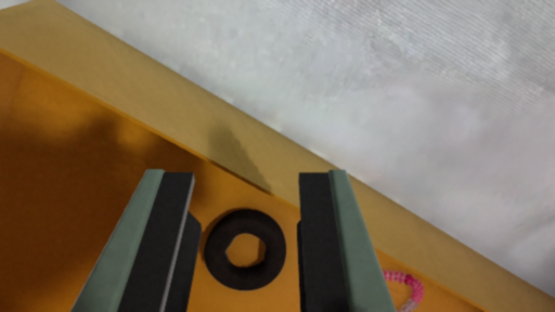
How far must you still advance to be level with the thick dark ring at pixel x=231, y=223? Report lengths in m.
About 0.072m.

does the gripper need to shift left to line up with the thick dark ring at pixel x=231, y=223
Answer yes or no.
yes

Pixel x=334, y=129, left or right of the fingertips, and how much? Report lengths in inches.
It's 1.4in to the right.

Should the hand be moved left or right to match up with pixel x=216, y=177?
Should be left.

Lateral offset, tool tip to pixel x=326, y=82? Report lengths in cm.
It comes to 3.1cm to the right.

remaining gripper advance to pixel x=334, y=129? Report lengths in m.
It's 0.093m.

